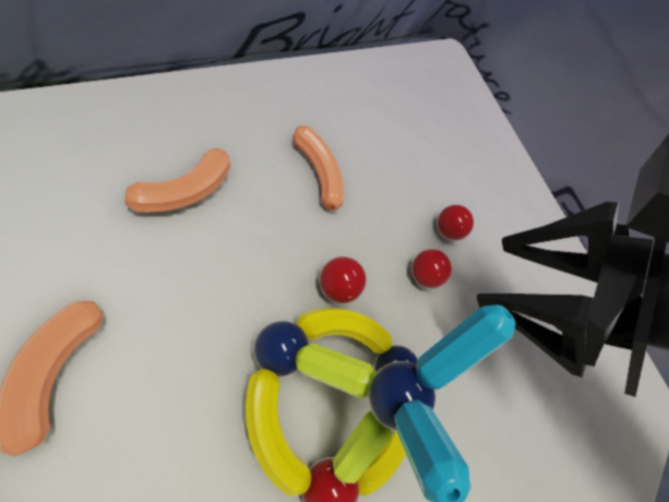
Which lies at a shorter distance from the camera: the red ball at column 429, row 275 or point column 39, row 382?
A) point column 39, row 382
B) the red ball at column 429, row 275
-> A
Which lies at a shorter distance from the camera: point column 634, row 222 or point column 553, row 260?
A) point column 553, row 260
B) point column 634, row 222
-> B
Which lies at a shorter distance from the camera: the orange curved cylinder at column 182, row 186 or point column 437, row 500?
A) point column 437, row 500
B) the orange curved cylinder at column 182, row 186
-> A
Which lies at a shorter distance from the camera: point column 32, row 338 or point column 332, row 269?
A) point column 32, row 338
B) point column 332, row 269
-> A
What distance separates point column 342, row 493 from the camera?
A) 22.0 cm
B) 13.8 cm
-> A
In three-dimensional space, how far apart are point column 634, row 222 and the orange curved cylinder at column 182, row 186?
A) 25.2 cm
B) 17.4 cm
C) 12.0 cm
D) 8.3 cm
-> A
